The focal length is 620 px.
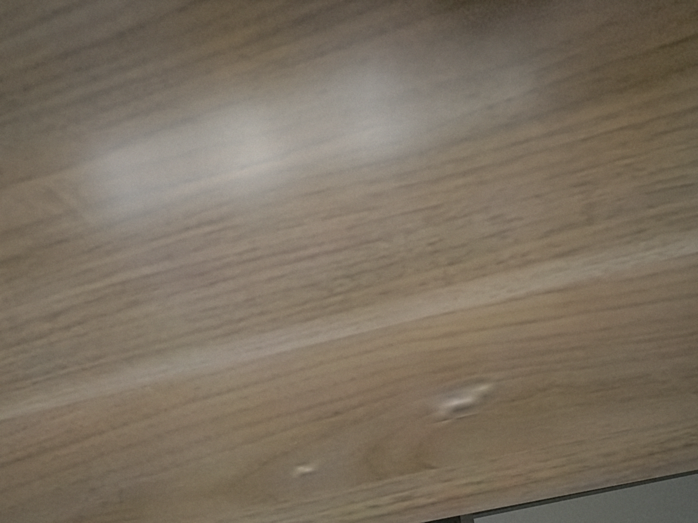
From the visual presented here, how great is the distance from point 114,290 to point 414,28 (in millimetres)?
153

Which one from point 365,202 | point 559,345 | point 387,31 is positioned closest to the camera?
point 387,31

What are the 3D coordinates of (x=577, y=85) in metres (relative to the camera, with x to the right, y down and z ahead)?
(0.078, -0.060, 0.212)

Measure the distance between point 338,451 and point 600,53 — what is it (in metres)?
0.19

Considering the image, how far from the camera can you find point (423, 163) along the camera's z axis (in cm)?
22.5

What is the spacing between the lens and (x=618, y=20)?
0.667 ft

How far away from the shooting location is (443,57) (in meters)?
0.21

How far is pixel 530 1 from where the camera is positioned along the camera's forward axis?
20.2cm

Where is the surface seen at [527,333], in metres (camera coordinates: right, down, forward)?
(0.072, 0.029, 0.252)

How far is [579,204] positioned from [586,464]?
0.12 m

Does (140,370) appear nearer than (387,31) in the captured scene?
No

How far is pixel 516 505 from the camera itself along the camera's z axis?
1.30 meters

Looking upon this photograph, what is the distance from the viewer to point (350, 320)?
0.827ft

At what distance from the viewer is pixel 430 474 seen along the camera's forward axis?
0.28 meters

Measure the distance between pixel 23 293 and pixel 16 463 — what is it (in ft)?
0.30

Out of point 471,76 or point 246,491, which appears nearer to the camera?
point 471,76

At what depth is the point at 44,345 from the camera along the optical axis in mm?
262

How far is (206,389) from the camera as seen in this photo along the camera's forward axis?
0.27m

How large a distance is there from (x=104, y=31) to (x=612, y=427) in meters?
0.26

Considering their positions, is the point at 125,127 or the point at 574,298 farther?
the point at 574,298

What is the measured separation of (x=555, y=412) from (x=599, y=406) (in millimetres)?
18

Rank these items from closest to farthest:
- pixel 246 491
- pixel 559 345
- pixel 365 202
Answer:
pixel 365 202 < pixel 559 345 < pixel 246 491

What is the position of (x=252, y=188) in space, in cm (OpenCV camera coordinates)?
(-3.6, -2.7, 23.1)
